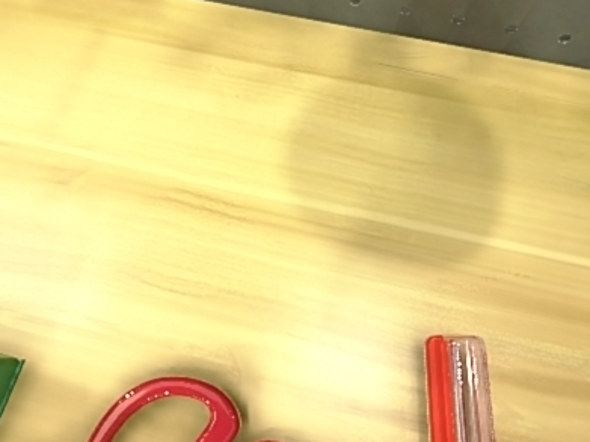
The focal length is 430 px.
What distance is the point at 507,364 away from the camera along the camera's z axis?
17.0cm

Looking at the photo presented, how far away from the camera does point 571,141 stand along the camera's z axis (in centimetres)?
20.3

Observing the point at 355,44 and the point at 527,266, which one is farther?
the point at 355,44

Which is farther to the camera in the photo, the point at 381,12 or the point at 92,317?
the point at 381,12

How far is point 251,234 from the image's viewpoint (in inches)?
7.43

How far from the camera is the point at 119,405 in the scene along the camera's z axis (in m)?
0.159

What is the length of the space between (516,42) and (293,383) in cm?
19.1

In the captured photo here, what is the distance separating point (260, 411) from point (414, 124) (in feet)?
0.475

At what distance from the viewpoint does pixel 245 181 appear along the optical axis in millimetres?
197

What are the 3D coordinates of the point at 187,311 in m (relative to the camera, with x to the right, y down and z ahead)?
(-0.045, 0.038, 0.178)

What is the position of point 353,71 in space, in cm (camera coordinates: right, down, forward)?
(2.9, -7.4, 21.7)

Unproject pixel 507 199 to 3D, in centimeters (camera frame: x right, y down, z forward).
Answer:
(9.5, -0.9, 19.3)

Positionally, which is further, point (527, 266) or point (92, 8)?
point (92, 8)

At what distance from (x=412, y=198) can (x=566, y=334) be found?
0.082m

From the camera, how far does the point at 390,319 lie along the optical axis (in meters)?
0.176

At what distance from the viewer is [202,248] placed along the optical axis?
18.7 cm

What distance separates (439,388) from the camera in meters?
0.151

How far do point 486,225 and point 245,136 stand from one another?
0.117 metres

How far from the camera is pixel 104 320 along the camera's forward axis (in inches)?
6.96

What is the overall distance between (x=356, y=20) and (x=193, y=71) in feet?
0.285

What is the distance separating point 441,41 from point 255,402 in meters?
0.194
